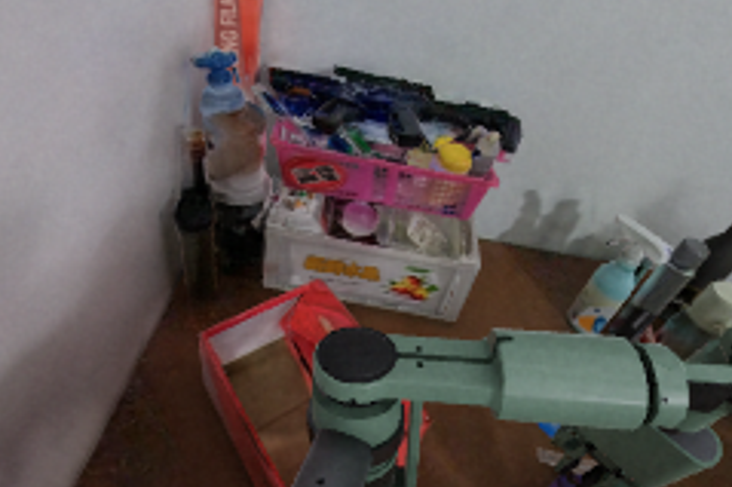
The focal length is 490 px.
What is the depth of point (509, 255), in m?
1.003
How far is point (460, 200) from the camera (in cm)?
74.0
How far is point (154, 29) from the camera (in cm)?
60.3
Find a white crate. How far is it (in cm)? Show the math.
Location: (347, 274)
Edges: (263, 258), (480, 268)
Span in the image = √((480 - 263)² + (268 - 258)²) = 217 px
True span ≈ 35.3 cm
Depth = focal length × true span / span in the image = 490 × 35.3 / 217 = 79.7 cm
